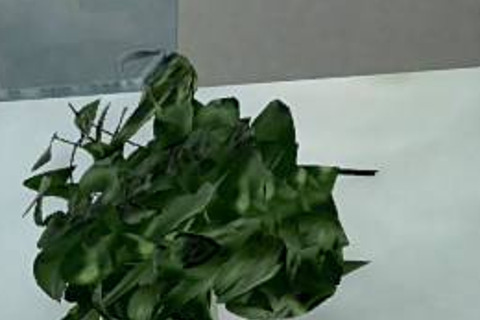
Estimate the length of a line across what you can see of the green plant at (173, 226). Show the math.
Actual size ≈ 25.6 cm
Endpoints: (72, 303), (295, 135)
Apparent size = √((295 − 72)² + (303 − 135)²) = 279 px
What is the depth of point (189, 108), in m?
0.682
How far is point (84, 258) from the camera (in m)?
0.552
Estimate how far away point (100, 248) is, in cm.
54.6
